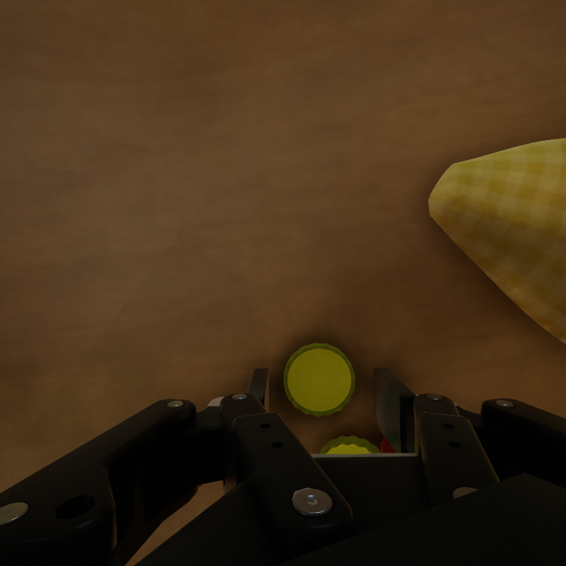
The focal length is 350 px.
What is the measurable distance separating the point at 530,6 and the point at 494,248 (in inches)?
4.65

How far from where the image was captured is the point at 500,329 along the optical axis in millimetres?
156

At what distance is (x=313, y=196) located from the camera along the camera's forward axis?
15.6 cm

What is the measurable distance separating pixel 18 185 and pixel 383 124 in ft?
0.550

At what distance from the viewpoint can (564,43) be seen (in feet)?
0.494

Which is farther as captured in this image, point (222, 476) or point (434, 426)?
point (222, 476)

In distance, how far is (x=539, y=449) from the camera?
0.096m

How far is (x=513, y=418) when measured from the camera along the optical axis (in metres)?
0.094

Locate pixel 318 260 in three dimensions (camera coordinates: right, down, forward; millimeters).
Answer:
(16, -10, 157)

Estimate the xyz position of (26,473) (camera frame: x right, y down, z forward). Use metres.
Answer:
(-0.121, 0.090, 0.165)

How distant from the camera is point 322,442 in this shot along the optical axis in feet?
0.525

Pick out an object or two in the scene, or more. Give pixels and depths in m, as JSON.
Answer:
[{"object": "yellow disc", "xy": [320, 375], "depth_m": 0.154}]

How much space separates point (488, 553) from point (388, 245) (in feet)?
0.473

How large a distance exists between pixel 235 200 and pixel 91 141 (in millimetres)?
71

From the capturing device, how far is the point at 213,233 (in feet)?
0.520

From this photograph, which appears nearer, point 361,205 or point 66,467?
point 66,467

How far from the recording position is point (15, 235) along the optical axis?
0.161 m
